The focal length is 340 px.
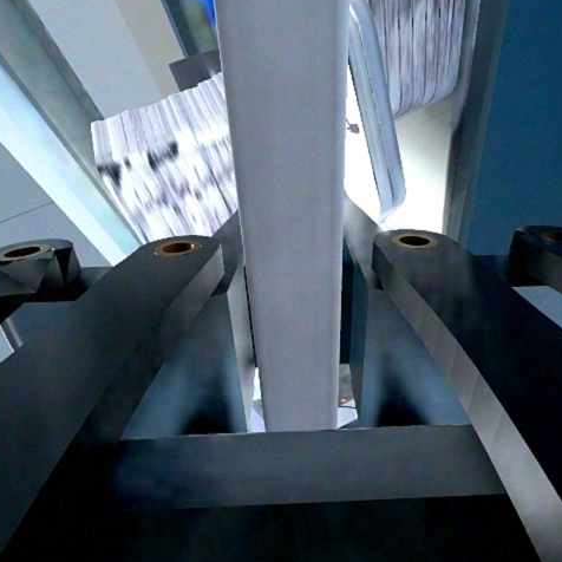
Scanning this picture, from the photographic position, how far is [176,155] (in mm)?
517

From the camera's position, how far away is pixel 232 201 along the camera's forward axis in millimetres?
558

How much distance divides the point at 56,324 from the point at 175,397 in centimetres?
2.5

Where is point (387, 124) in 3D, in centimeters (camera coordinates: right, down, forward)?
(8.3, -12.0, 25.6)

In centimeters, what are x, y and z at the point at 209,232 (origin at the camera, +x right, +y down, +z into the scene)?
(-11.3, -7.9, 57.0)

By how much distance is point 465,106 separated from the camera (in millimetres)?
331

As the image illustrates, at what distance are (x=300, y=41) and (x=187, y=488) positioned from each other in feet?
0.126

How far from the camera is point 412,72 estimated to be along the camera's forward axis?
0.311 m

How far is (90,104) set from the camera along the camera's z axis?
2.932ft

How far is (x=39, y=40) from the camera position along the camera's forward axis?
79.7 cm

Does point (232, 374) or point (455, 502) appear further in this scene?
point (232, 374)

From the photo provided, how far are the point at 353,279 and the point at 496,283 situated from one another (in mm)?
26

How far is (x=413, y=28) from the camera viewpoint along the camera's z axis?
0.288m

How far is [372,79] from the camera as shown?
243 mm

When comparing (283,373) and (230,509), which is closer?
(230,509)

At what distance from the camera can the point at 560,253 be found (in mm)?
38

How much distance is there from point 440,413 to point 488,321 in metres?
0.031

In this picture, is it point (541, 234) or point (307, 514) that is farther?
point (541, 234)

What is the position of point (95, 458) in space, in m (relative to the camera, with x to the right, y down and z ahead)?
(-0.011, 0.011, 0.021)

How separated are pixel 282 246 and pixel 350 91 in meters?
0.257

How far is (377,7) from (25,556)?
0.359 metres
